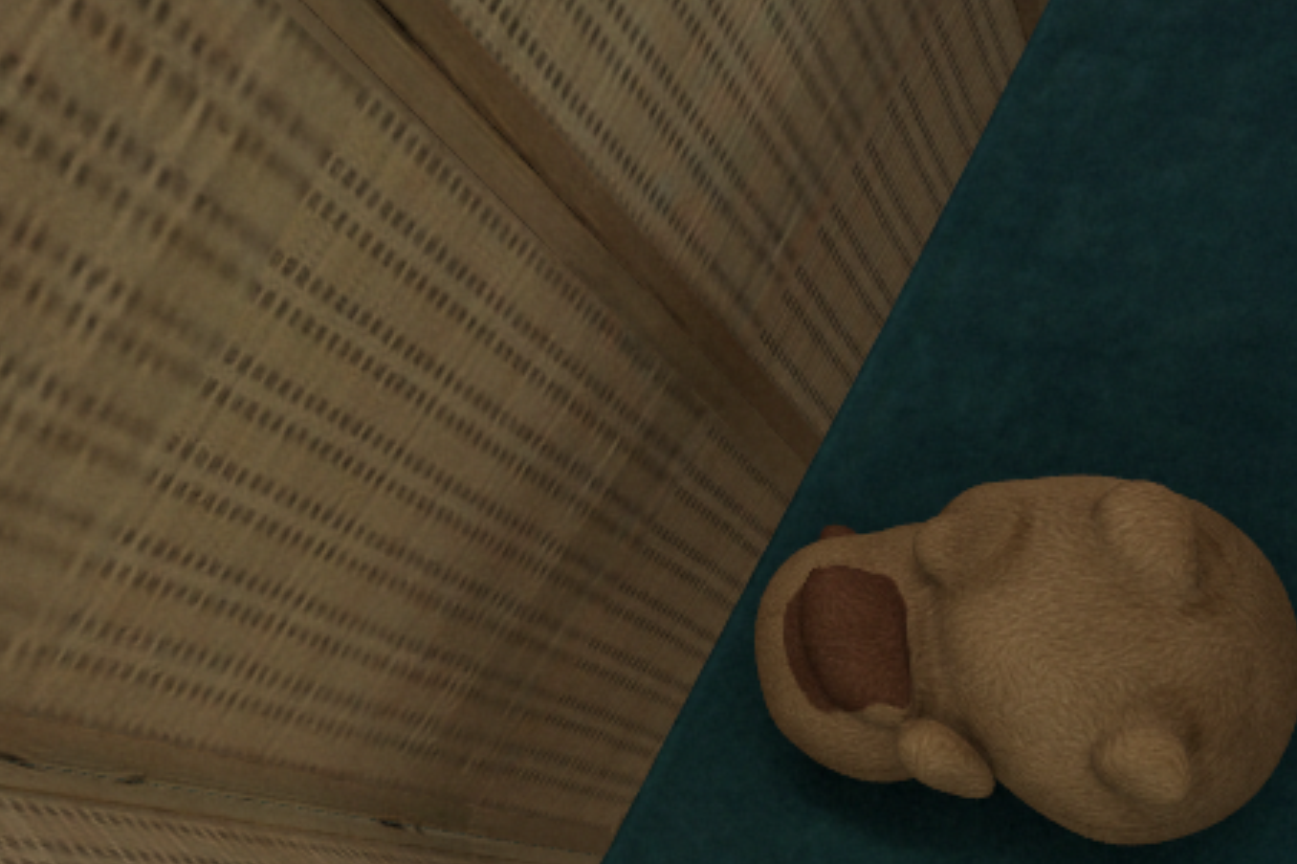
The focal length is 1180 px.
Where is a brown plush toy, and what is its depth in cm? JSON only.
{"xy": [1134, 724], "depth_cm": 42.1}
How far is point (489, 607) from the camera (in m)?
0.999
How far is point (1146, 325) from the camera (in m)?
0.575
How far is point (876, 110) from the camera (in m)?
1.069
